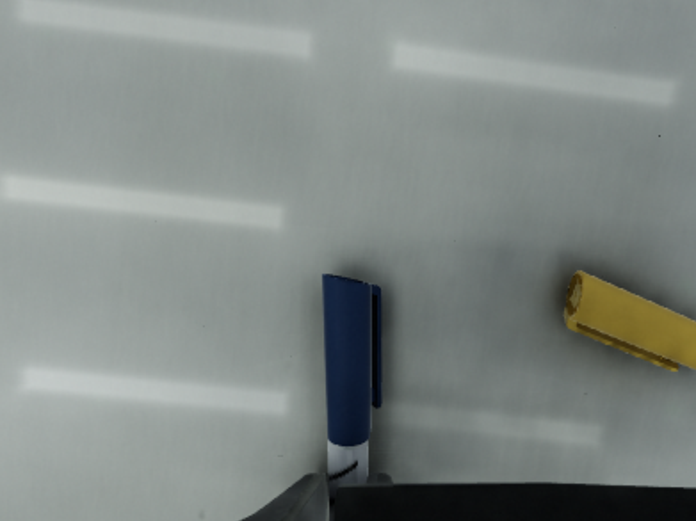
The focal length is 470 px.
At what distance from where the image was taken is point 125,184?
0.404 ft

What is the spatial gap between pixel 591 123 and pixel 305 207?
74 mm

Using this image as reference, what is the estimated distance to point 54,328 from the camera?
0.428ft

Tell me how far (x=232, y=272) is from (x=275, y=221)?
0.017m

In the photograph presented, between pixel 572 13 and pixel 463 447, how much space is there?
0.113 meters

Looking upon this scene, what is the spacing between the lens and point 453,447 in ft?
0.407

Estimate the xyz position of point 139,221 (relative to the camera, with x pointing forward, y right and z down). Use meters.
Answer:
(0.124, -0.052, -0.010)

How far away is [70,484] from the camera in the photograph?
0.137m

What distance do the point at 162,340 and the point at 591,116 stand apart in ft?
0.403

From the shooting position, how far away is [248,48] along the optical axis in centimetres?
11.5

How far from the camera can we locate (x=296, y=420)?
0.128 meters

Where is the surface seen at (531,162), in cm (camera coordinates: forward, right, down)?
(11.2, 4.6, -2.4)

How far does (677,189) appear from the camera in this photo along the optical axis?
0.109 m

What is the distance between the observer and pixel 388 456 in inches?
4.97
